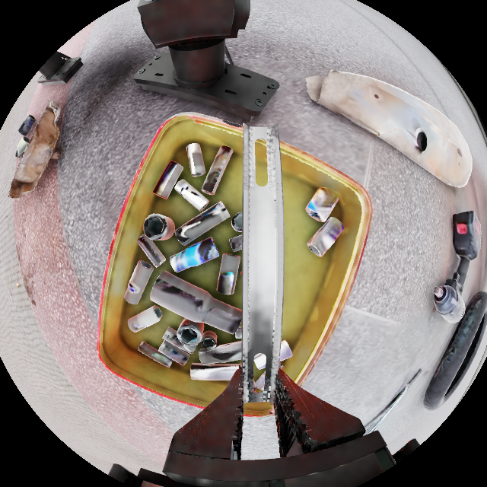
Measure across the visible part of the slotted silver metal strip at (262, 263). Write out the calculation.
Physical size: about 2.2 cm
Edge pixels: (241, 263), (284, 264)
Apparent size = sqrt((284 - 241)^2 + (264 - 263)^2) = 43 px
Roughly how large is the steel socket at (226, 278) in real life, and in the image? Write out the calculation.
Physical size: about 4.1 cm
Edge pixels: (224, 294), (231, 254)
Apparent size = sqrt((231 - 224)^2 + (294 - 254)^2) = 41 px
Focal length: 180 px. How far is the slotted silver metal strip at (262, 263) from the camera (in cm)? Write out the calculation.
Depth = focal length * physical size / apparent size = 180 * 2.2 / 43 = 9.2 cm
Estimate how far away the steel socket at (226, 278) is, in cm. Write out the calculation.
Depth = focal length * physical size / apparent size = 180 * 4.1 / 41 = 18.0 cm
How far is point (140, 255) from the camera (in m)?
0.186
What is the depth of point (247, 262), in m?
0.096
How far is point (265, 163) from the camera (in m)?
0.194
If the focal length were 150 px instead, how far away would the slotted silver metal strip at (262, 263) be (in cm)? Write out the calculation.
Depth = focal length * physical size / apparent size = 150 * 2.2 / 43 = 7.7 cm
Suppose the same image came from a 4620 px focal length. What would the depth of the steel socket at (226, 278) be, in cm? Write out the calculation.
Depth = focal length * physical size / apparent size = 4620 * 4.1 / 41 = 462.0 cm
